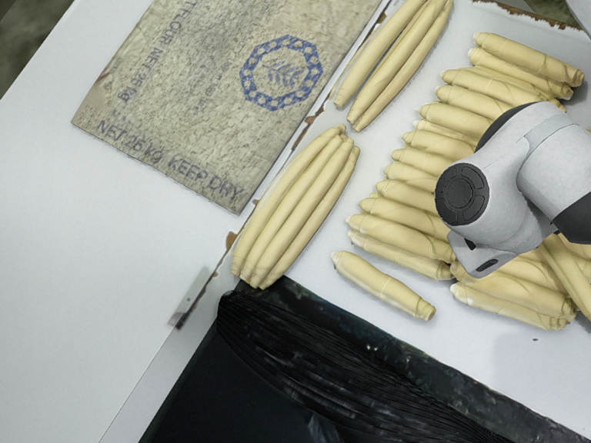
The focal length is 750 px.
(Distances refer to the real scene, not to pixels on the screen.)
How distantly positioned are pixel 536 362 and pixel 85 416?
29.22 inches

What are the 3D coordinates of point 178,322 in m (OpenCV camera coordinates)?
(-0.200, 0.174, 1.282)

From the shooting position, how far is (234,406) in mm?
1122

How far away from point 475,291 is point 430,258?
0.280 feet

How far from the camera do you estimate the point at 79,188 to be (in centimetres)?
144.7

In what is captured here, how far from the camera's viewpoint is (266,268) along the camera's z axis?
4.053 ft

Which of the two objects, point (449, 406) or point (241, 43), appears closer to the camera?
point (449, 406)

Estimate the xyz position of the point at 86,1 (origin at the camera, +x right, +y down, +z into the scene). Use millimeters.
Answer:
(-456, -481, 1629)

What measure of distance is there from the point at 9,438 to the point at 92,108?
64.3 cm

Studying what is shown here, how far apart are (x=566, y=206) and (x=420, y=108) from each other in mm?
487

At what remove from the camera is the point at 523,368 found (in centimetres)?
110.3

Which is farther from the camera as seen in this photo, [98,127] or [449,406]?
[98,127]

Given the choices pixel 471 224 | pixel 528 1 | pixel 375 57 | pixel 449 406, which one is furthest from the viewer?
pixel 528 1

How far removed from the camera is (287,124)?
4.470 feet

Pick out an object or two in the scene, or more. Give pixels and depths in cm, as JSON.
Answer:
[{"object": "pale dough roll", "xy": [549, 301], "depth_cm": 107.7}, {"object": "grey woven sack", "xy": [179, 80], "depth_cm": 146.8}]

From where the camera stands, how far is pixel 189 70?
1.471m

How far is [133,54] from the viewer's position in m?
1.524

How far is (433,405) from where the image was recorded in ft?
3.512
